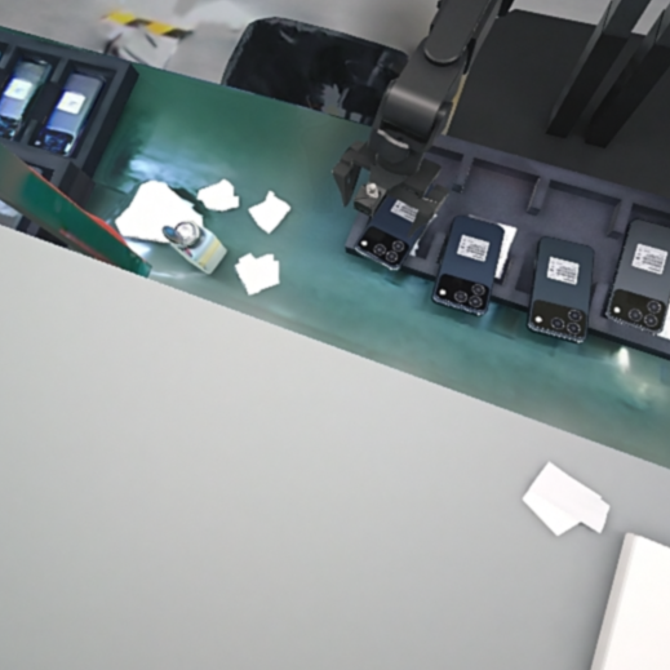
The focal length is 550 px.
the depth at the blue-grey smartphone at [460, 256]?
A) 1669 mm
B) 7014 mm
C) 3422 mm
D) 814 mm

D

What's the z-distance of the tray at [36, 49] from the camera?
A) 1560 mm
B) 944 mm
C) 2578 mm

B

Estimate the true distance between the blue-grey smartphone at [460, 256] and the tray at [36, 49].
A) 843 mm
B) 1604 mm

A

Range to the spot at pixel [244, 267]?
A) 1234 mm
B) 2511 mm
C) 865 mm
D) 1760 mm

C

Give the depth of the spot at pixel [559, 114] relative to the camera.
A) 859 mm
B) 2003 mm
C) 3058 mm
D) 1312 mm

D

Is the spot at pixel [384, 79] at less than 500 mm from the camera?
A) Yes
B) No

B

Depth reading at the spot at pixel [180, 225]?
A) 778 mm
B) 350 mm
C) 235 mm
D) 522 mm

A

